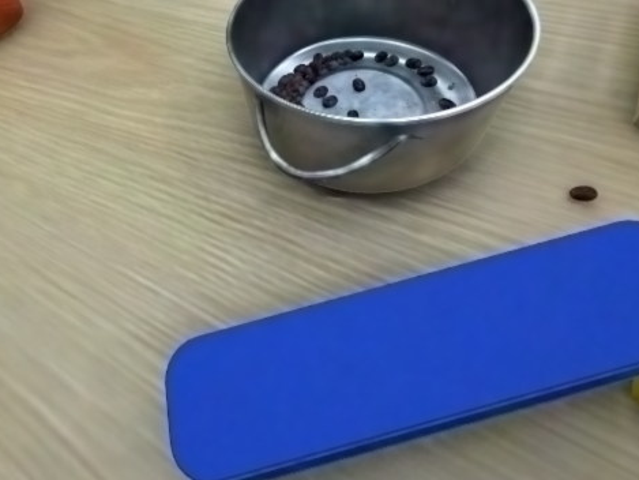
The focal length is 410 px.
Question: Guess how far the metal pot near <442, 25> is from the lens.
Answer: roughly 20.6 centimetres

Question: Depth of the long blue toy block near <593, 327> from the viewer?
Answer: roughly 10.5 centimetres

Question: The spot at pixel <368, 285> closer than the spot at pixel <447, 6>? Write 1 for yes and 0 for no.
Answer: 1

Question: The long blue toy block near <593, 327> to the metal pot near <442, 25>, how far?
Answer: roughly 16.5 centimetres

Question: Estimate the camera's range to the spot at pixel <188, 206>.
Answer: roughly 18.1 centimetres

